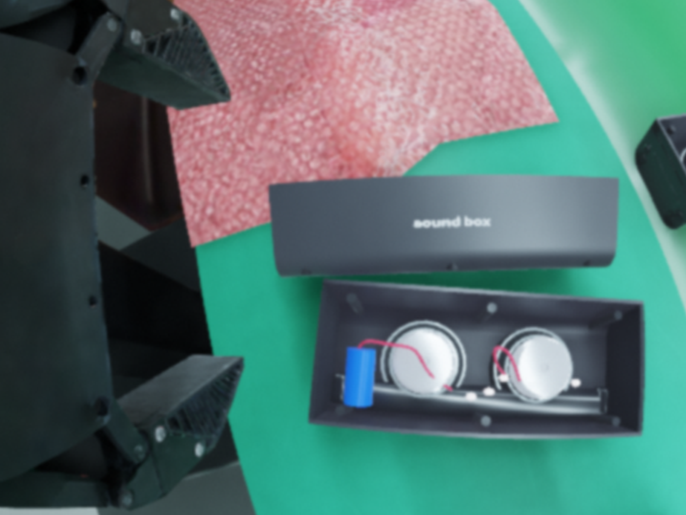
Input: Need depth of the black speaker housing seen at (582,226) from the camera.
Output: Roughly 23.1 cm from the viewpoint.
Input: dist the spot at (590,315) to the black speaker housing seen at (582,226)?
Output: Somewhere around 8.1 cm.
Input: The spot at (142,298) — depth?
Output: About 60.7 cm from the camera.
Input: Which has the lower depth value, the spot at (590,315) or the spot at (119,193)?
Output: The spot at (590,315) is in front.
Input: Which of these two is further from the camera: the spot at (89,312), the spot at (587,411)?
Output: It's the spot at (587,411).
Input: How far into the scene is the spot at (500,193), counting from the camera?
Output: Roughly 23.5 cm.
Input: Depth to the spot at (468,344), please.
Output: About 30.0 cm.
